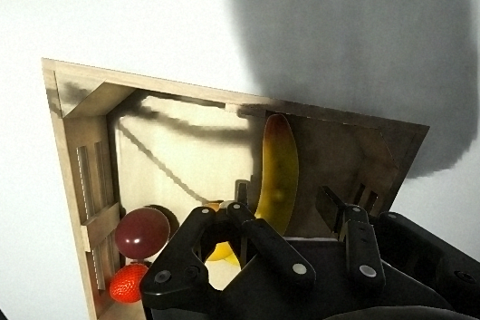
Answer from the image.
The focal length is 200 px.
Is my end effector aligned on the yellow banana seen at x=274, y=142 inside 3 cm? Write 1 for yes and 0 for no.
0
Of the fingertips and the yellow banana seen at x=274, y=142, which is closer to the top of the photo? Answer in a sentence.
The yellow banana seen at x=274, y=142 is closer to the top edge than the fingertips.
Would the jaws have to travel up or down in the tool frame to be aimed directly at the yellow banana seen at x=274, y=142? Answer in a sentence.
In the end effector's frame, pointing straight at the yellow banana seen at x=274, y=142 requires the gripper to move up.
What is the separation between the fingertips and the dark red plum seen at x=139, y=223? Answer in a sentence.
The separation between the fingertips and the dark red plum seen at x=139, y=223 measures 14.1 cm.
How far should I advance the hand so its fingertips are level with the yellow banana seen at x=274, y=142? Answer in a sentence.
The axial distance from the jaws to the yellow banana seen at x=274, y=142 is 1.3 cm.
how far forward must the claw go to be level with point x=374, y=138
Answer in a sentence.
The forward distance from the fingertips along the gripper's axis to point x=374, y=138 is 0.8 cm.
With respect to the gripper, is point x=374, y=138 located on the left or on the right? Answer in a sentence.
From the hand's current position, point x=374, y=138 is to the right.
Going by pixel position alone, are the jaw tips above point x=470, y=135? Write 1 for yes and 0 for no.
0.
